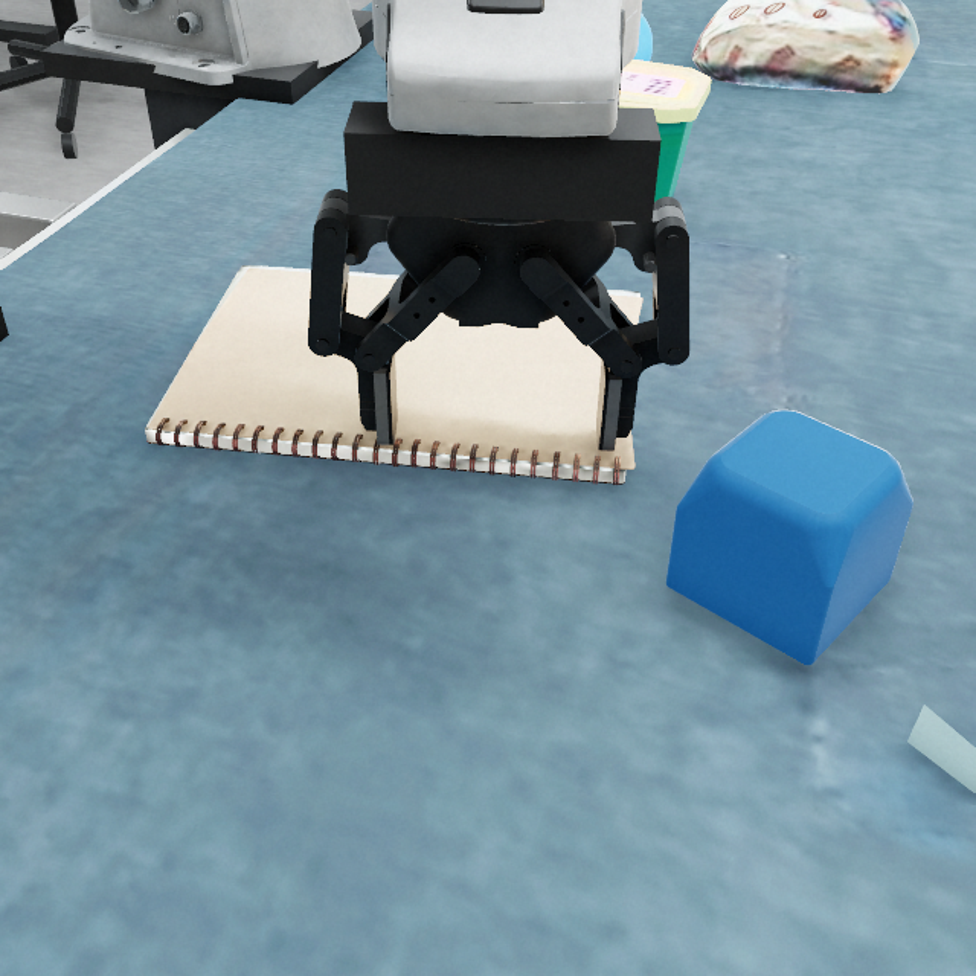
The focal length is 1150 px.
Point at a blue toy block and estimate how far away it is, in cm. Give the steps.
Pixel: (818, 534)
Opposite edges: (736, 625), (845, 433)
Size in the image = √((845 - 736)² + (625 - 433)²) = 221 px
Physical size ≈ 7.8 cm
Depth = focal length · physical size / size in the image = 1150 · 7.8 / 221 = 40.6 cm
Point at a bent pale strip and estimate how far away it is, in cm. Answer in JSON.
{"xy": [927, 729], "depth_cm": 36.6}
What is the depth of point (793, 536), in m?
0.378
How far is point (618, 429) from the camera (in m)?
0.474
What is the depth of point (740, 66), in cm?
84.0
